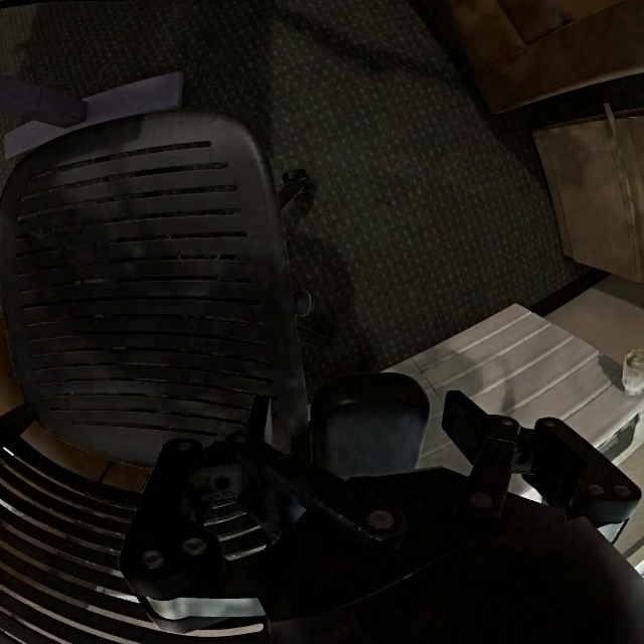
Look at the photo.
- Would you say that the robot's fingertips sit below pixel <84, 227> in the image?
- Yes.
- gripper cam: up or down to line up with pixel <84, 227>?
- In the picture, up.
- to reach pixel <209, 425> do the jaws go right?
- no
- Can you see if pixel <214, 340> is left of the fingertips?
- yes
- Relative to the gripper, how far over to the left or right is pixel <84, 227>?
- 0.301 m to the left, more or less.
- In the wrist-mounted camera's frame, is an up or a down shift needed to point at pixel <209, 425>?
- Go down to aim at pixel <209, 425>.
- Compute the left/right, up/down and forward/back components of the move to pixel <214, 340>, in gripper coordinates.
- Go 0.136 m to the left, 0.029 m down and 0.249 m forward.
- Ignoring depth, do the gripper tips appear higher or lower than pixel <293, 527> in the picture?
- In the picture, the gripper tips appear higher than pixel <293, 527>.
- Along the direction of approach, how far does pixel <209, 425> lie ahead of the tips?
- Approx. 0.271 m.
